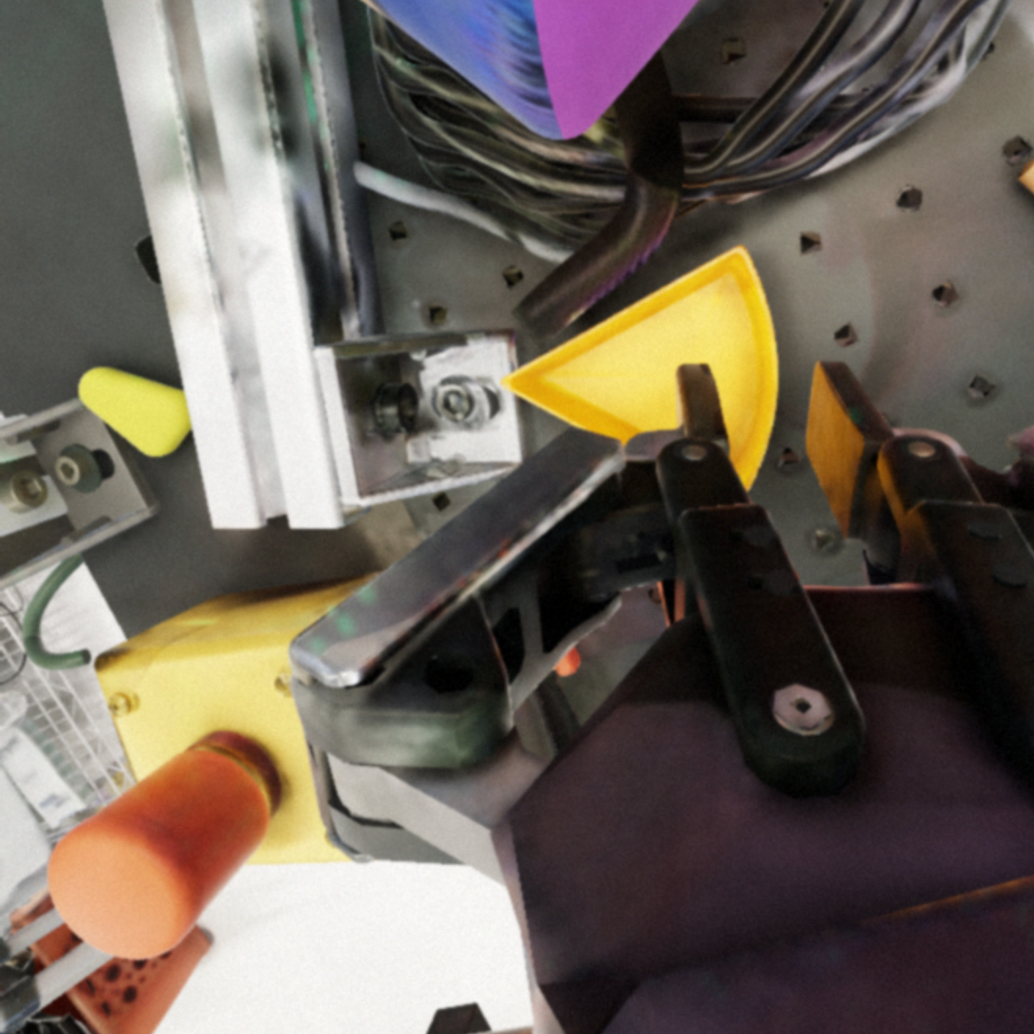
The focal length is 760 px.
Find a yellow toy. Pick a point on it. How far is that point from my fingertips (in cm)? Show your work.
Where the fingertips would meet: at (759, 403), depth ~ 17.0 cm
Yellow toy: at (143, 405), depth ~ 24.9 cm
Forward = object depth - fingertip depth = 24.9 - 17.0 = 7.9 cm
Right of the fingertips ~ -18.5 cm
Down from the fingertips ~ -0.3 cm
Distance = sqrt(forward**2 + right**2 + down**2) = sqrt(7.9**2 + (-18.5)**2 + (-0.3)**2) = 20.1 cm
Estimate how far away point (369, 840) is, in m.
0.090
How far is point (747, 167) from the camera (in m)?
0.156
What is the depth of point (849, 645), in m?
0.089
